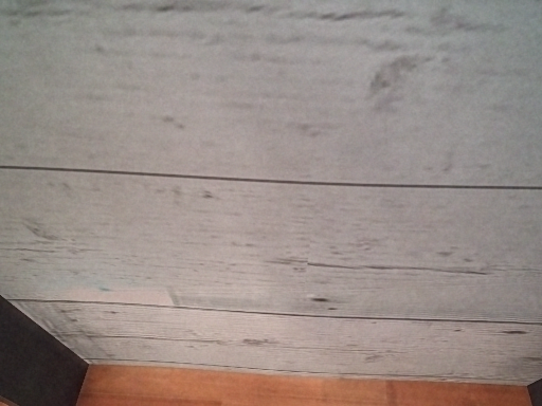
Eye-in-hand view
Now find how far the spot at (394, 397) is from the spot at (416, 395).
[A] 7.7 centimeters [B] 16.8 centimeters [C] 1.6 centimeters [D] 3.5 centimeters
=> [C] 1.6 centimeters
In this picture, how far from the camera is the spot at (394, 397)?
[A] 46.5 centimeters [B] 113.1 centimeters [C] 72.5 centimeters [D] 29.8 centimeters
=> [D] 29.8 centimeters
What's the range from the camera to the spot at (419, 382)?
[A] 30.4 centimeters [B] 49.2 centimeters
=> [A] 30.4 centimeters
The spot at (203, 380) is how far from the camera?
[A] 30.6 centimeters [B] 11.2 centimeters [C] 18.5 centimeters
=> [A] 30.6 centimeters
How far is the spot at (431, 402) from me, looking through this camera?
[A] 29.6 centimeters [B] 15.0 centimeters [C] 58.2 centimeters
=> [A] 29.6 centimeters
